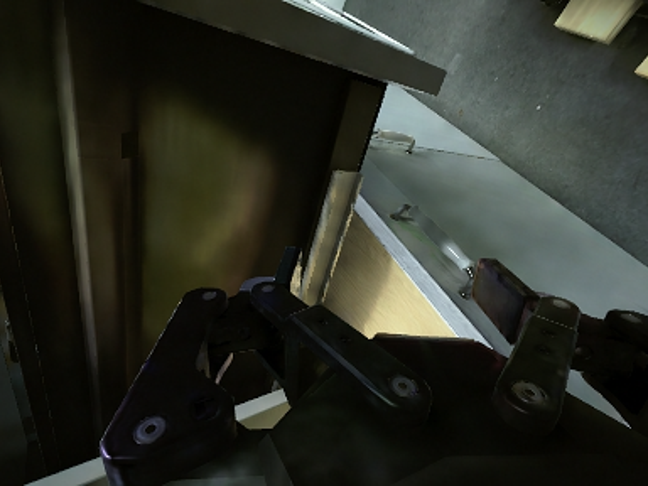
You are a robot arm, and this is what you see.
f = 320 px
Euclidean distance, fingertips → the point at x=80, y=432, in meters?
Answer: 0.271 m
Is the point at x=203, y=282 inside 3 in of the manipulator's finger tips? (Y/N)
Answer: N
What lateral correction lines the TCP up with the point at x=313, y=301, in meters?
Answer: left: 0.043 m
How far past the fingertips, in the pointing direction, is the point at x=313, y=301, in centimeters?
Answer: 11.0 cm
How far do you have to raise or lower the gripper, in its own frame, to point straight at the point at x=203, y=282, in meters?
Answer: down: 0.046 m
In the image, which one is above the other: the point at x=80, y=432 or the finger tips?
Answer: the finger tips
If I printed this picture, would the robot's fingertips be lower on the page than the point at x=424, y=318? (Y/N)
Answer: N
